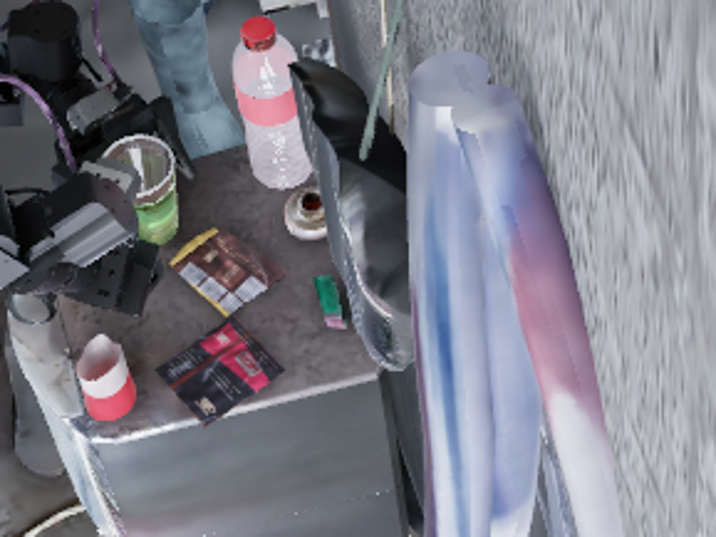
distance from camera to the point at (278, 268)? Reply in plain English.
About 8.3 feet from the camera.
If you measured straight from the point at (350, 424) to the point at (278, 268) with a ruler, what would you get? Reply in plain English.
I get 0.6 feet.
Along the camera's depth axis, how much farther is the point at (187, 21) than the point at (102, 342)? Reply in plain English.
Looks like 4.6 feet.
